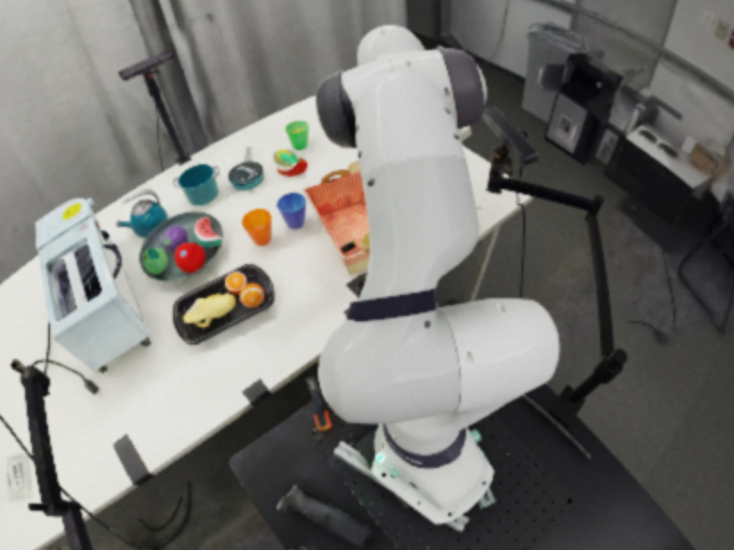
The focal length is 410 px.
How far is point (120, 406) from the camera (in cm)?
87.6
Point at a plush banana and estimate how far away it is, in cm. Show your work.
Pixel: (199, 311)
Opposite edges: (188, 323), (228, 294)
Apparent size = √((228 − 188)² + (323 − 294)²) = 49 px
Real size ≈ 11.6 cm
Distance from the camera = focal length × real size ÷ apparent size = 410 × 11.6 ÷ 49 = 97.1 cm
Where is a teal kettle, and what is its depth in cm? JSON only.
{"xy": [138, 227], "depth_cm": 112.0}
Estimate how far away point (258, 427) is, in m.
1.62
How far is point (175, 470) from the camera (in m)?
1.55
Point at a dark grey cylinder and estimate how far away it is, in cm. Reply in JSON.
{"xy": [336, 518], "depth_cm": 65.3}
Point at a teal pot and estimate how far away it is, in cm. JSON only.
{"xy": [195, 183], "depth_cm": 123.4}
